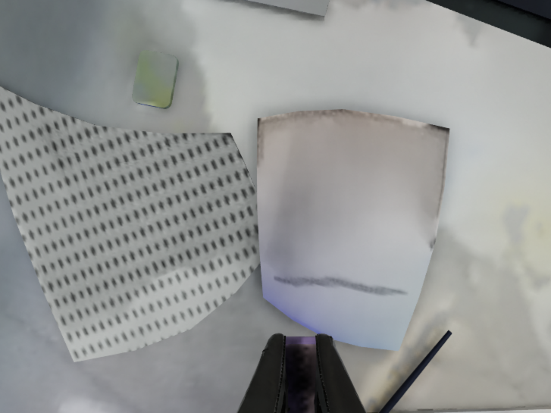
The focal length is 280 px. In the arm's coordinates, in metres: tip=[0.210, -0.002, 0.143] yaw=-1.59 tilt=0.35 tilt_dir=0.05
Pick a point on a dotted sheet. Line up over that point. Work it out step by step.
Dotted sheet: pixel (95, 258)
Where the gripper would land: (302, 276)
Offset right in the image ≈ -0.118 m
Offset up in the image ≈ 0.007 m
Image right, in the arm's axes = (cos(yaw), sin(yaw)) = (cos(-1.59), sin(-1.59)) = (-0.019, -1.000)
Image up, in the arm's axes = (-sin(yaw), cos(yaw)) = (1.000, -0.019)
Move = offset right × image right + offset up × image up = -0.118 × (-0.019, -1.000) + 0.007 × (1.000, -0.019) = (0.009, 0.118) m
Target = tip + move = (0.210, -0.002) + (0.009, 0.118) = (0.219, 0.116) m
Length of the move = √(0.009² + 0.118²) = 0.118 m
Lined up before moving (within 0.02 m)? 0.118 ≥ 0.02, so no
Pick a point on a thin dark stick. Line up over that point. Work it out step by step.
Thin dark stick: pixel (389, 404)
Where the gripper would land: (302, 276)
Offset right in the image ≈ 0.048 m
Offset up in the image ≈ -0.070 m
Image right, in the arm's axes = (cos(yaw), sin(yaw)) = (cos(-1.59), sin(-1.59)) = (-0.019, -1.000)
Image up, in the arm's axes = (-sin(yaw), cos(yaw)) = (1.000, -0.019)
Move = offset right × image right + offset up × image up = 0.048 × (-0.019, -1.000) + (-0.070) × (1.000, -0.019) = (-0.071, -0.047) m
Target = tip + move = (0.210, -0.002) + (-0.071, -0.047) = (0.139, -0.049) m
Length of the move = √((-0.071)² + (-0.047)²) = 0.085 m
Lined up before moving (within 0.02 m)? 0.085 ≥ 0.02, so no
